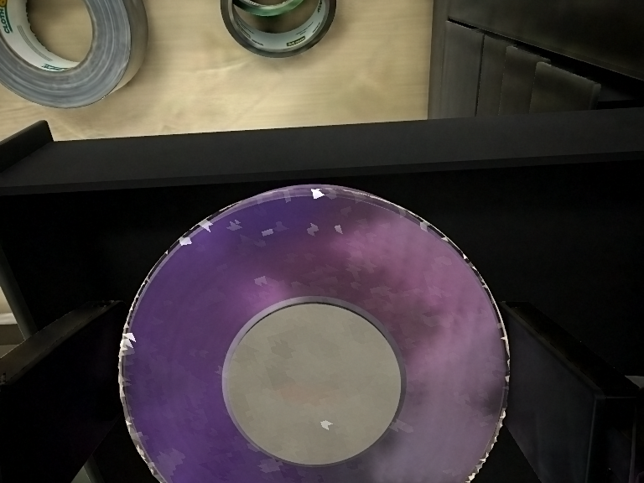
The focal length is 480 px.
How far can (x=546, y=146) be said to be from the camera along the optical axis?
0.133 meters

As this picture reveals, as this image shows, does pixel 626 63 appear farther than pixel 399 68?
No

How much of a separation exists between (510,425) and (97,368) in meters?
0.075

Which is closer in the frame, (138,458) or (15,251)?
(15,251)

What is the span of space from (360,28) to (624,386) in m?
0.440

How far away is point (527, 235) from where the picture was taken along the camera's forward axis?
0.601 feet

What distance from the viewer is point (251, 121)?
48.6cm

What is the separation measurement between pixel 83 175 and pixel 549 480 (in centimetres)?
12.9

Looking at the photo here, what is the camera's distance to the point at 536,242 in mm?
185

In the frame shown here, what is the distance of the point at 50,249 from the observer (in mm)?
160

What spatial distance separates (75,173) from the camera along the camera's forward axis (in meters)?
0.135

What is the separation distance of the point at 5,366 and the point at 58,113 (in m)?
0.490

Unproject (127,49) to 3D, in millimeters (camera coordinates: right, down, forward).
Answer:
(-164, -162, 406)

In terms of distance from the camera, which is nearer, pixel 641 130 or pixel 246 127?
pixel 641 130

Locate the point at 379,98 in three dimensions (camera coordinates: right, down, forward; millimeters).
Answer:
(57, -142, 476)

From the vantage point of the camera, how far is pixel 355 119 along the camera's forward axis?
19.14 inches

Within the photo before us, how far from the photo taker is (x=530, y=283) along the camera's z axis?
0.636 ft
